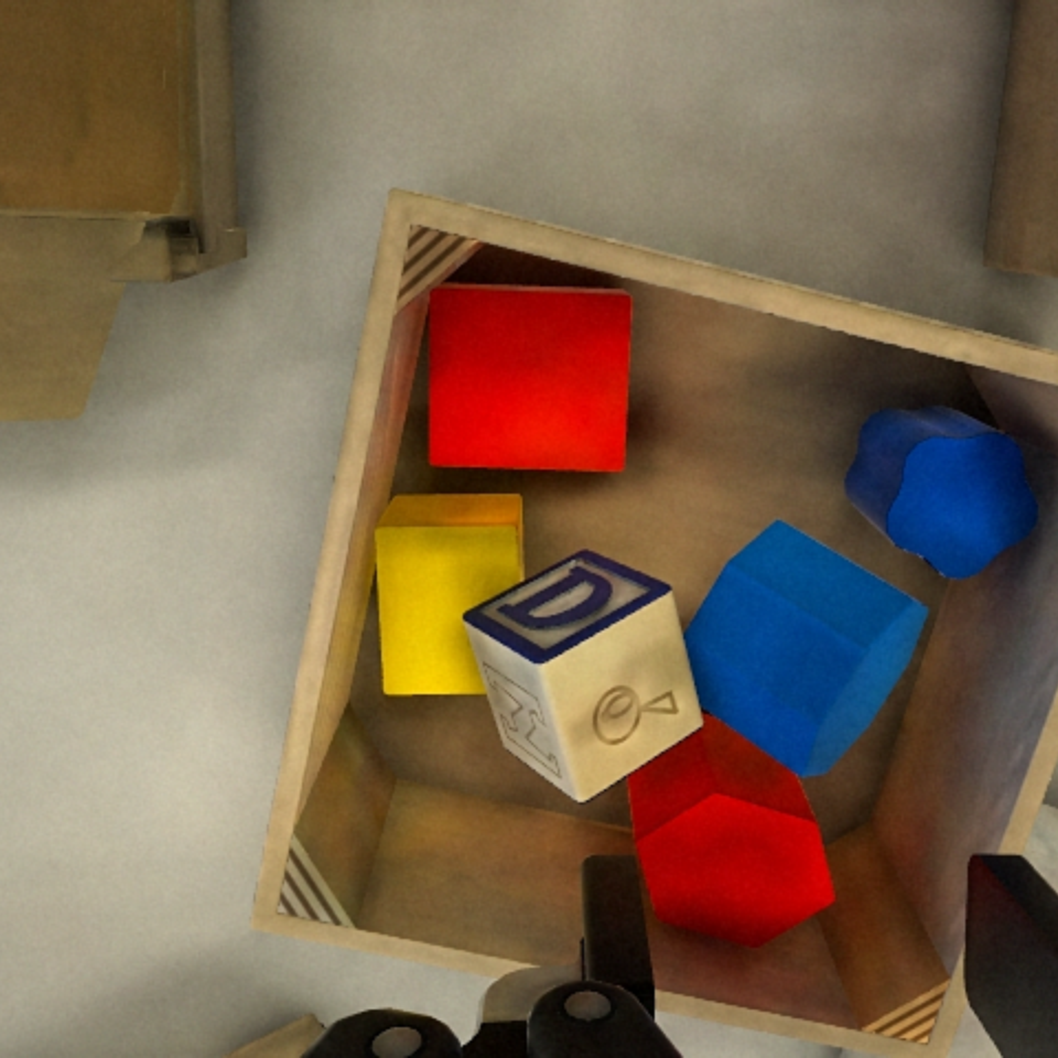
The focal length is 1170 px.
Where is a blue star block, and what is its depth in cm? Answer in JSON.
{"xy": [937, 503], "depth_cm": 21.7}
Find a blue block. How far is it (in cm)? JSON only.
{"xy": [832, 662], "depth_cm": 19.8}
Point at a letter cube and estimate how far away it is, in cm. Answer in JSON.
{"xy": [602, 622], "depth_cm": 20.0}
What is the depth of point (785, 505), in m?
0.250
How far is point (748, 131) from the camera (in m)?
0.234
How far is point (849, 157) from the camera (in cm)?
23.6
